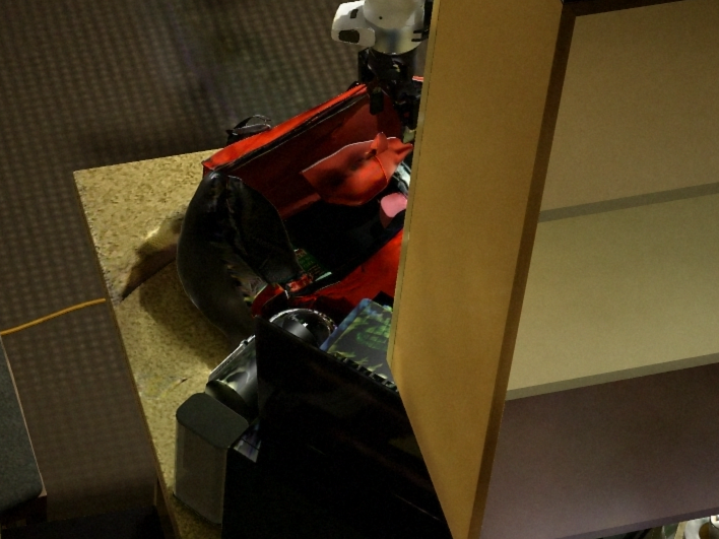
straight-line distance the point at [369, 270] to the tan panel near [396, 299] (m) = 0.9
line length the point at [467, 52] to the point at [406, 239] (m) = 0.4
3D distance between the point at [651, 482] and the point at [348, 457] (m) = 0.5
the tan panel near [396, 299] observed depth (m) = 3.4
